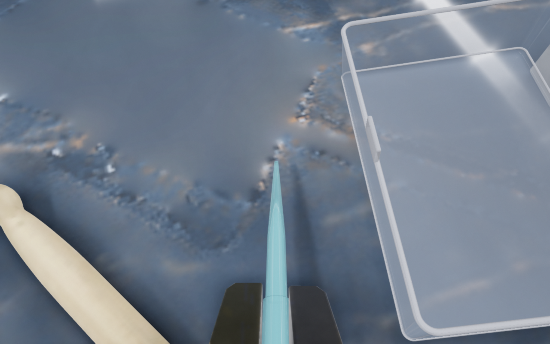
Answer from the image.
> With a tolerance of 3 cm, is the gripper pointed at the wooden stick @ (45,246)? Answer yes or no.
no
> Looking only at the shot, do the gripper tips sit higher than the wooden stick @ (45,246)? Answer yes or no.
no
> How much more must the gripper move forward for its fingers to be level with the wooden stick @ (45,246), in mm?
12 mm
